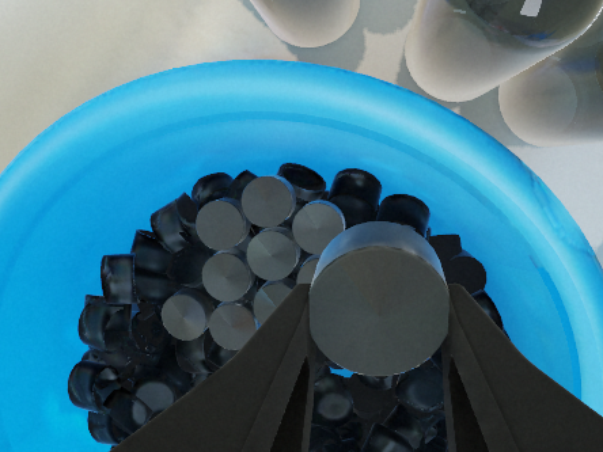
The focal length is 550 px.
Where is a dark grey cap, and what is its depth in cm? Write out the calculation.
Location: (375, 326)
Edge pixels: (378, 221), (378, 375)
Apparent span = 375 − 221 = 154 px
Actual span ≈ 3.1 cm
Distance from the camera = focal length × actual span / apparent span = 550 × 3.1 / 154 = 11.1 cm
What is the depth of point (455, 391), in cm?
9.6
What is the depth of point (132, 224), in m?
0.31
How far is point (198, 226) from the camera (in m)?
0.29
